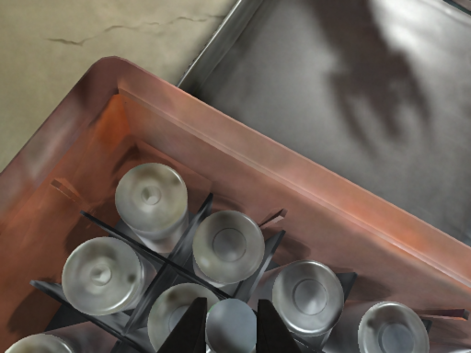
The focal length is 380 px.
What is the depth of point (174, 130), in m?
0.163
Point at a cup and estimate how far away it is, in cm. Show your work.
Position in the image: (223, 264)
Edge pixels: (228, 210), (228, 284)
Apparent size = 284 - 210 = 74 px
Actual size ≈ 3.4 cm
Distance = focal length · actual size / apparent size = 380 · 3.4 / 74 = 17.5 cm
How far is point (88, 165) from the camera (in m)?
0.175
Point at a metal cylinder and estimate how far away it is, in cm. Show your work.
Position in the image: (151, 194)
Edge pixels: (130, 228), (183, 181)
Apparent size = √((183 - 130)² + (228 - 181)²) = 71 px
Actual size ≈ 3.3 cm
Distance = focal length · actual size / apparent size = 380 · 3.3 / 71 = 17.7 cm
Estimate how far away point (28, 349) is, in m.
0.155
